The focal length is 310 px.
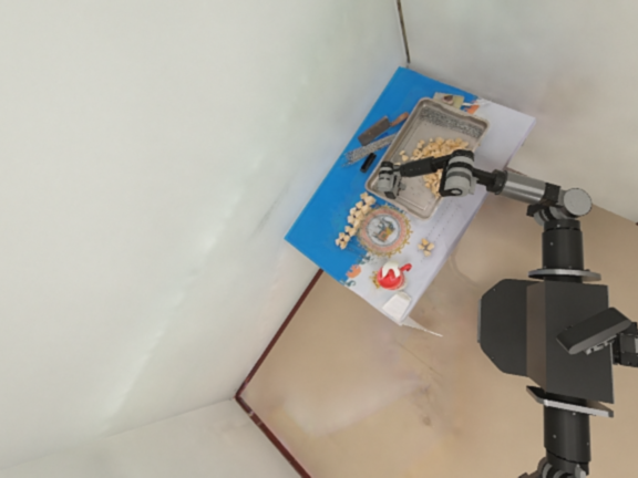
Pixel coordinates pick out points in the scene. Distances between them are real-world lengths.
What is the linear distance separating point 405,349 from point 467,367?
0.42 meters

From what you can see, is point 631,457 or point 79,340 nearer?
point 79,340

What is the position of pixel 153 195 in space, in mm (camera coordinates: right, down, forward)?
(-552, -147, 1097)

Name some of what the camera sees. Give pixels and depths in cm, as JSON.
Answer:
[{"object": "steel tray", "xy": [414, 203], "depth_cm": 154.0}]

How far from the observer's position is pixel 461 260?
2.11 m

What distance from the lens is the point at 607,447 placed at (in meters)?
1.58

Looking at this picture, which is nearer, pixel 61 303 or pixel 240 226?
pixel 61 303

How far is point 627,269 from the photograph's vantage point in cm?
170.9

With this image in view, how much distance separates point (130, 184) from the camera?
1021 millimetres

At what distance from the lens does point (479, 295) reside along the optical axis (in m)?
2.01

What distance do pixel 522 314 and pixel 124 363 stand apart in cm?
199.6

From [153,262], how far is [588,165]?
2.23 meters

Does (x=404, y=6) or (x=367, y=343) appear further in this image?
(x=367, y=343)

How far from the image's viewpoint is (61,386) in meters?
1.24

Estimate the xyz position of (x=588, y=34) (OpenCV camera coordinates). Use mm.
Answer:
(982, -741, 1023)

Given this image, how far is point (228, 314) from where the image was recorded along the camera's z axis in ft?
5.99

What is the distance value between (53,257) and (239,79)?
798mm

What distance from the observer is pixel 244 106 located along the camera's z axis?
45.95 inches
